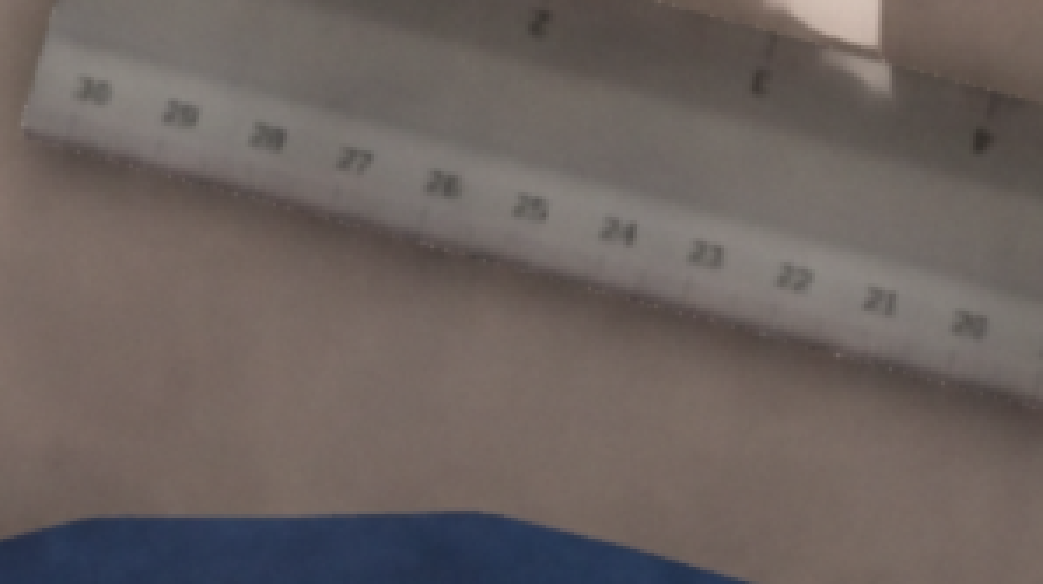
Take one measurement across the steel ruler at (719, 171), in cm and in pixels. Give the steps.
Actual span: about 3.3 cm
Edges: (682, 314), (758, 28)
Apparent span = sqrt((758 - 682)^2 + (314 - 28)^2) = 296 px
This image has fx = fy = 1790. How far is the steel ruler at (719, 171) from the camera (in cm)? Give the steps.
Distance from the camera = focal length * actual span / apparent span = 1790 * 3.3 / 296 = 20.0 cm
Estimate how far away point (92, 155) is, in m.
0.197
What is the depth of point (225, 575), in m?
0.063
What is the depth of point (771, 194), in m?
0.197
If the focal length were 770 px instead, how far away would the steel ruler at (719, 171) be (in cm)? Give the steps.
Distance from the camera = focal length * actual span / apparent span = 770 * 3.3 / 296 = 8.6 cm
